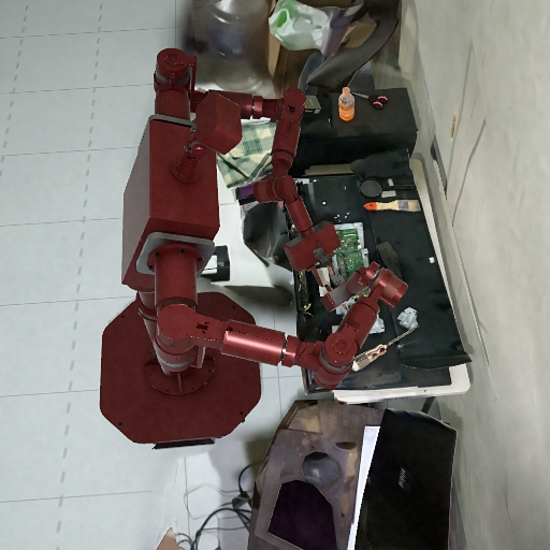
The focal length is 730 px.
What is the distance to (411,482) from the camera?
1.862m

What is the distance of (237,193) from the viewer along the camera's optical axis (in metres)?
2.732

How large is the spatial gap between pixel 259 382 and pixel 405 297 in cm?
70.5

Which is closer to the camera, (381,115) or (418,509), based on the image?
(418,509)

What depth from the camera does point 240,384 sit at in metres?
2.557

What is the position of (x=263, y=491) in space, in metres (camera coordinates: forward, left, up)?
(1.992, 0.031, -0.589)

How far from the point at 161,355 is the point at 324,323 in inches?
25.14

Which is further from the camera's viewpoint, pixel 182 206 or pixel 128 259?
pixel 128 259

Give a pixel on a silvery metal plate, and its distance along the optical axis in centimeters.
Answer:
(355,226), 221.8 centimeters

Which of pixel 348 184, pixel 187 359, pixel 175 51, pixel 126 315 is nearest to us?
pixel 187 359

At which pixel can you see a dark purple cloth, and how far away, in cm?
(310, 525), 190.8 cm

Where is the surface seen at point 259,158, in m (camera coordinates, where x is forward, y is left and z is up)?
(2.714, 0.058, 0.432)

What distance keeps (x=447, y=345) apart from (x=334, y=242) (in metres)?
0.425

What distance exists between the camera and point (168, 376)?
256.6 centimetres

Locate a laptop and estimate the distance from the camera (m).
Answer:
(384,512), 1.798 m

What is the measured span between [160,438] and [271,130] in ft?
4.004

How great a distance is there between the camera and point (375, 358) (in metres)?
1.988

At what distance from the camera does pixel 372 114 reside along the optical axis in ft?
7.689

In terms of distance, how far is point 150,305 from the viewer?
6.983 feet

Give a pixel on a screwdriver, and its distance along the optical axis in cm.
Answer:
[377,351], 198.6 cm

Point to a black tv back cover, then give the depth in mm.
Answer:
(442, 345), 2015 mm

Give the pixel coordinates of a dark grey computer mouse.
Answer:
[312,466]

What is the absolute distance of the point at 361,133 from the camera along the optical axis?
2303 mm
